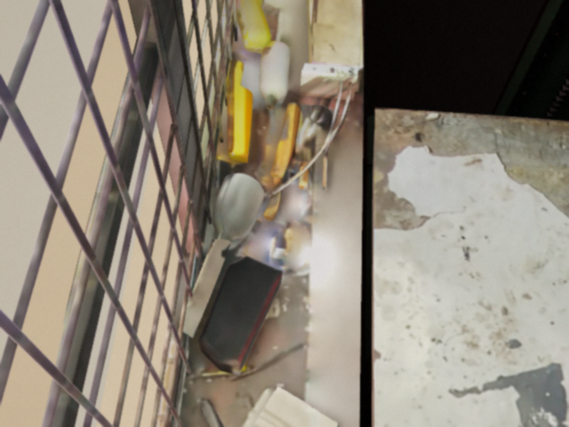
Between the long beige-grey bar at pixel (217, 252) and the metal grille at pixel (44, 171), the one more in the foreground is the metal grille.
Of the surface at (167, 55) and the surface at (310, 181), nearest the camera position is the surface at (167, 55).
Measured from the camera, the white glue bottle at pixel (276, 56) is 28.9 inches away.
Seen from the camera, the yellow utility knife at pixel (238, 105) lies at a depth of 28.1 inches.
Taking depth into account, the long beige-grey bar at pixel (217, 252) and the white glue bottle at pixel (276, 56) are 10.2 inches apart.
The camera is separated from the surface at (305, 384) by 23.1 inches.
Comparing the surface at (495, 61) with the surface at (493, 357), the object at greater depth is the surface at (495, 61).
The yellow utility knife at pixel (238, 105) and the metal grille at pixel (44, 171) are 20.1 inches apart.
